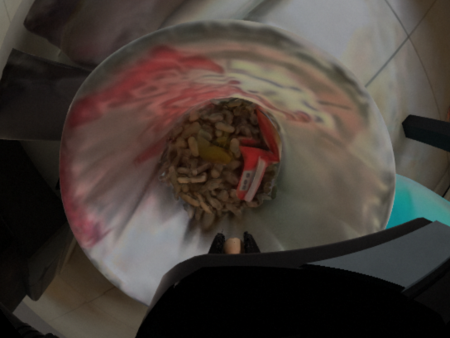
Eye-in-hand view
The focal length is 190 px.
Tell me the gap between the fingertips and the red wrapper at (262, 156). Give it in m.

0.148 m in a straight line.

